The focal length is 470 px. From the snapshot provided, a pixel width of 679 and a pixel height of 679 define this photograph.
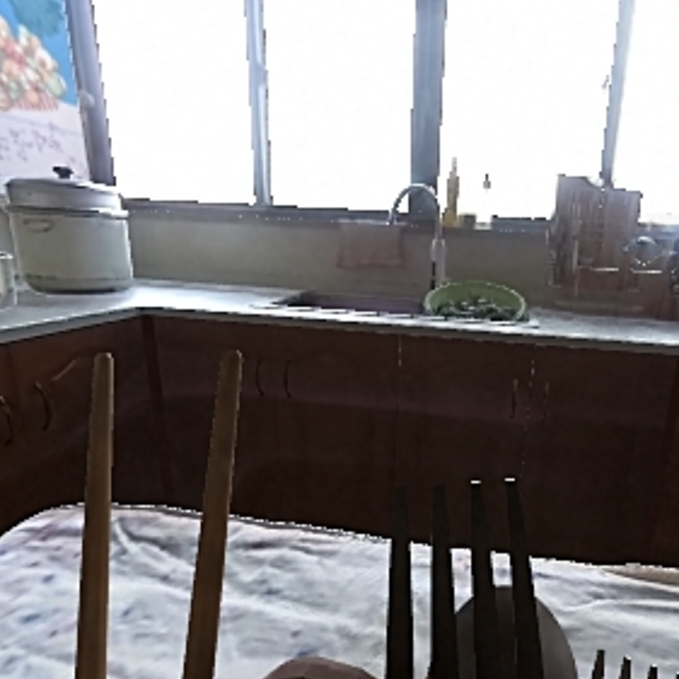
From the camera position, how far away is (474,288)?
4.948 ft

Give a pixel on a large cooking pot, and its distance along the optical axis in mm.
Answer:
[61,245], 1512 mm

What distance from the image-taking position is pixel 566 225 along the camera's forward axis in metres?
1.401

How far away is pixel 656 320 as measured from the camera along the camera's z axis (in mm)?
1289

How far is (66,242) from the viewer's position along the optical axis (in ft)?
4.965

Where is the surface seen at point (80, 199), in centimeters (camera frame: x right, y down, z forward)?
(-62.0, -35.2, 151.0)

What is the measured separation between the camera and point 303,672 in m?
0.092

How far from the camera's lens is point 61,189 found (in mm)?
1488

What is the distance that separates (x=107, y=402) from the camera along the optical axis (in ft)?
0.455

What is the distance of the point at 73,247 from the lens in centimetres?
152.0
